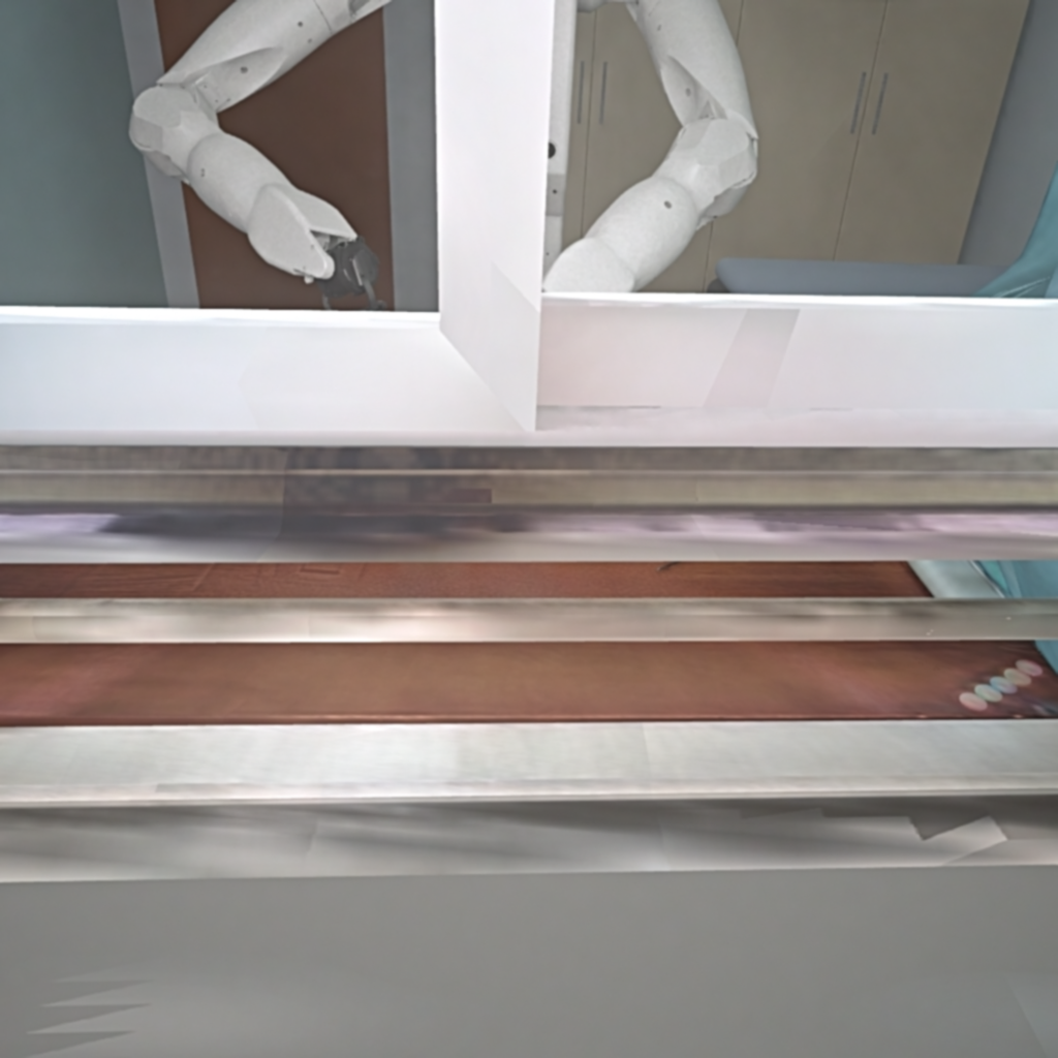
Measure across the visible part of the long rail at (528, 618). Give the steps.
Real span ≈ 3.5 cm
Edge pixels: (528, 598), (529, 641)
Apparent span = √((529 - 528)² + (641 - 598)²) = 43 px
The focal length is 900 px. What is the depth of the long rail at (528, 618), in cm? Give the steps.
Depth = focal length · real span / apparent span = 900 · 3.5 / 43 = 73.3 cm
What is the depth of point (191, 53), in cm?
134.2
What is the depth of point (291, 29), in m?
1.347
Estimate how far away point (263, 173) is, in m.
1.228
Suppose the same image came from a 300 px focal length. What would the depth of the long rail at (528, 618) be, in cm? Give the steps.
Depth = focal length · real span / apparent span = 300 · 3.5 / 43 = 24.4 cm
